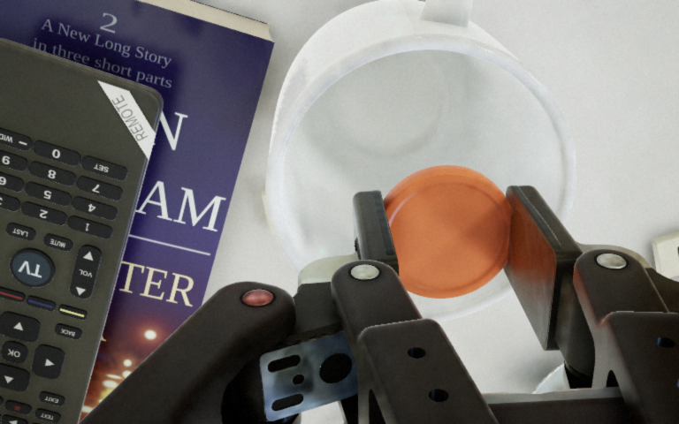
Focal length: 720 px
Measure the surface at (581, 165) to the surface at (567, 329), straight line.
About 179mm.

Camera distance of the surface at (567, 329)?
About 133mm.

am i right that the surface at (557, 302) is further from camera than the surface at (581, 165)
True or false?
False.

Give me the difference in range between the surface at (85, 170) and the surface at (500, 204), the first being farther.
About 67mm.

